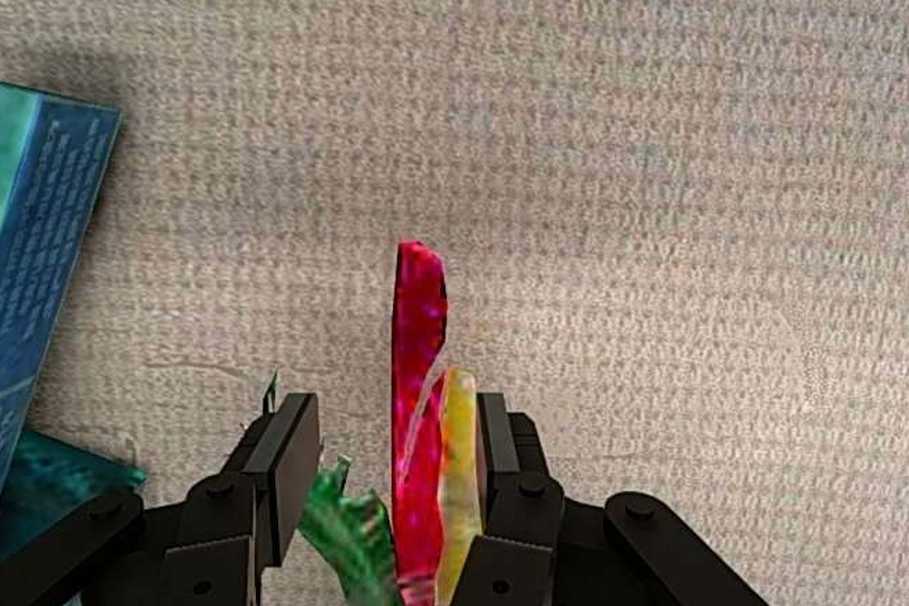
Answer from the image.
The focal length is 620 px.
(1) how should u move the fingers to reach point (664,158) (side, height, depth)
Use a full sentence.
Solution: The gripper-frame move from the fingertips to point (664,158) is 99 millimeters to the right, 60 millimeters up and 104 millimeters forward.
(2) Give the up/down error between the gripper's forward axis and point (908,132), measured in the wrist camera view. Use a full sentence.
Solution: The end-effector-frame vertical offset from the gripper line to point (908,132) comes out to 70 millimeters up.
(3) Along the approach direction, how far is point (908,132) past the fingertips? Use a full sentence.
Solution: Projected onto the approach axis, the distance from the fingertips to point (908,132) comes to 104 millimeters.
